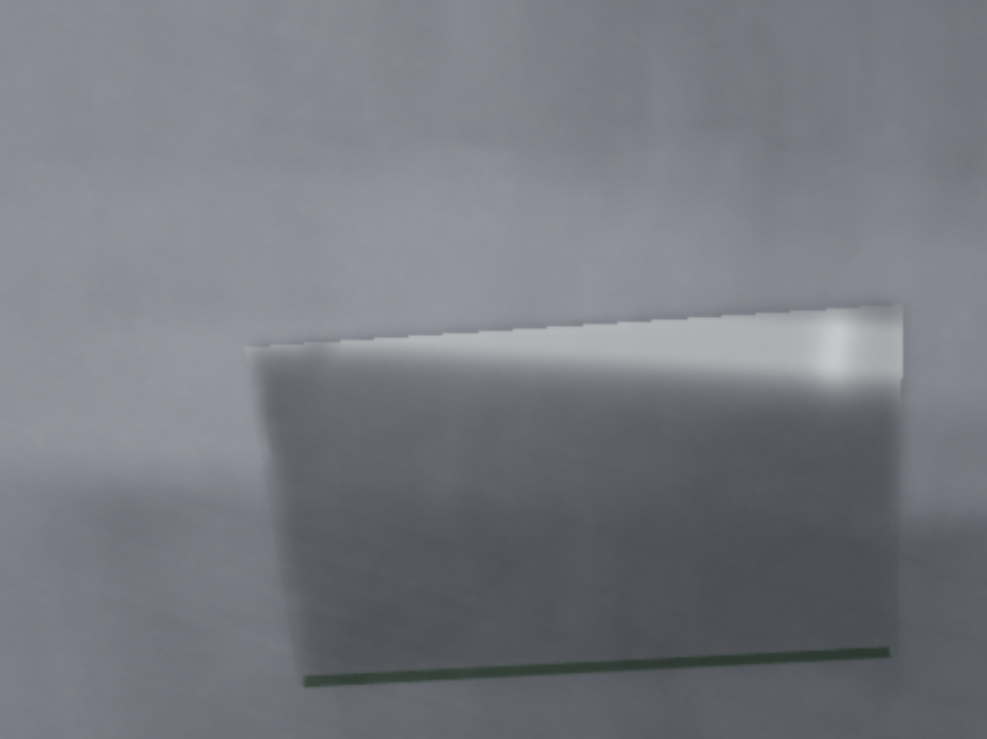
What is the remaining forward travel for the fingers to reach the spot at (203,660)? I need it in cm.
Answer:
4.6 centimetres or so.
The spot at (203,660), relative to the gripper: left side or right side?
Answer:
From what I can see, left.
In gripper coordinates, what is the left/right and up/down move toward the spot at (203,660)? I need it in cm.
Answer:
Move 4.0 centimetres to the left and 3.0 centimetres down.
